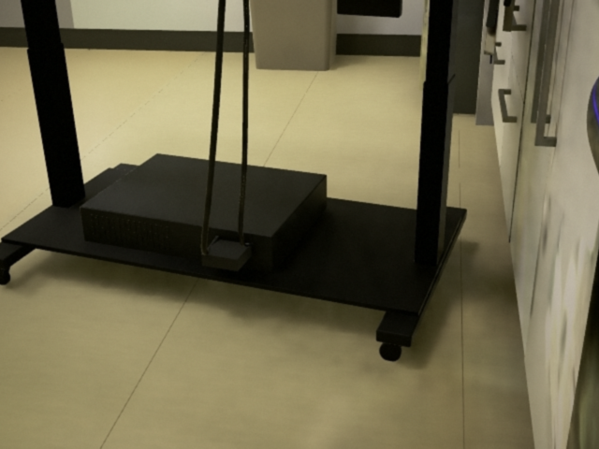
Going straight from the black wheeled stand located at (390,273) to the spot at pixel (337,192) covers 68cm.
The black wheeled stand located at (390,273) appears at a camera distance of 172cm.
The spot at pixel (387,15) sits 133cm from the camera.
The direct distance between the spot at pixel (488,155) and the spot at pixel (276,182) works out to 95cm.
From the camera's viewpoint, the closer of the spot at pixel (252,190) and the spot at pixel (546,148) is the spot at pixel (546,148).
